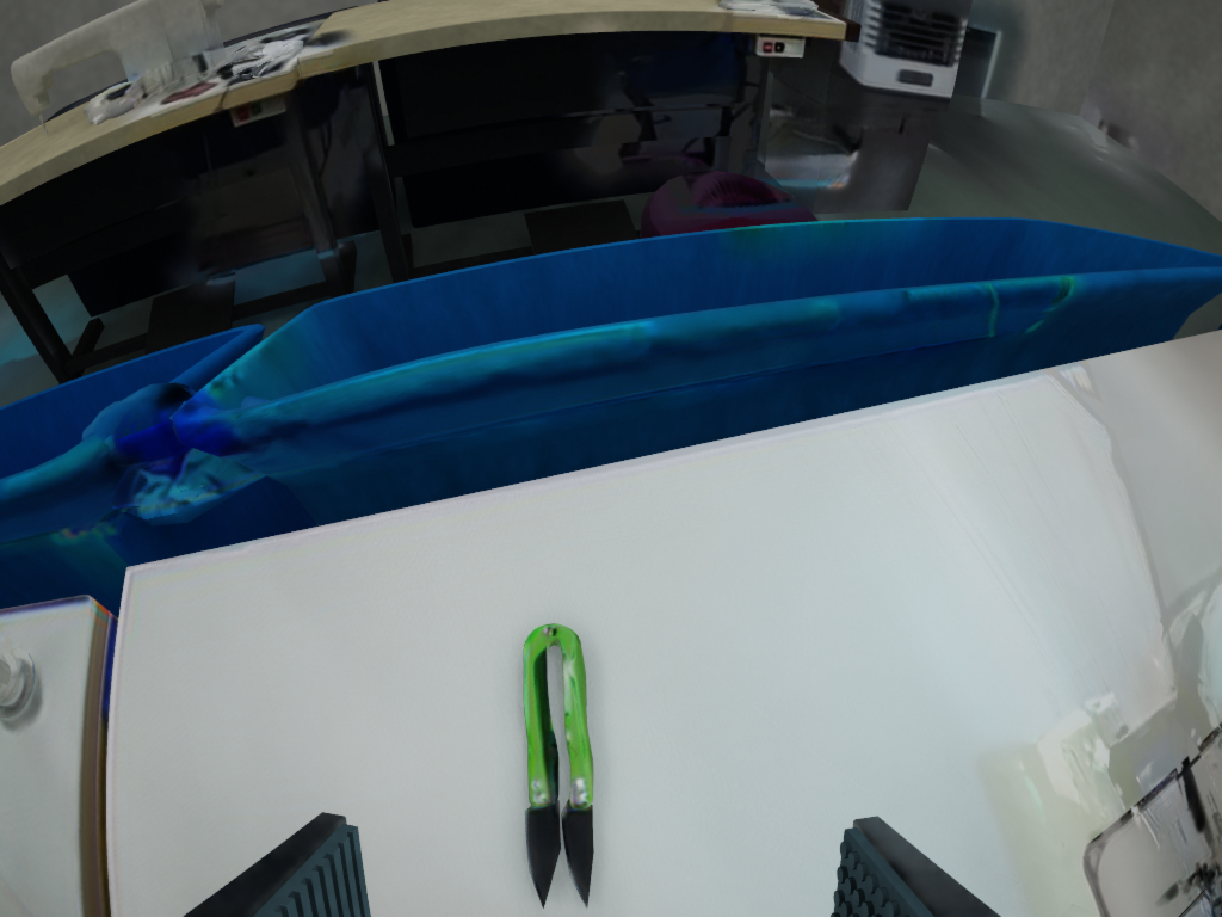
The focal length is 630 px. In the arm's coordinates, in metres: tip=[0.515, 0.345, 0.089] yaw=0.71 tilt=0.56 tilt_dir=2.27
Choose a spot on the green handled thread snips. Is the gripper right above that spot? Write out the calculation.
Green handled thread snips: at (576, 804)
Where the gripper would land: (603, 872)
Gap right in the picture ≈ -0.008 m
Gap up in the picture ≈ 0.024 m
Picture right, in the arm's axes = (cos(yaw), sin(yaw)) = (cos(0.71), sin(0.71)) = (0.758, 0.652)
Picture up, in the arm's axes = (-sin(yaw), cos(yaw)) = (-0.652, 0.758)
Move = gap right × picture right + gap up × picture up = -0.008 × (0.758, 0.652) + 0.024 × (-0.652, 0.758) = (-0.022, 0.013) m
Target = tip + move = (0.515, 0.345) + (-0.022, 0.013) = (0.493, 0.358) m
Length of the move = √((-0.022)² + 0.013²) = 0.026 m
Lined up (within 0.02 m)? 0.026 ≥ 0.02, so no
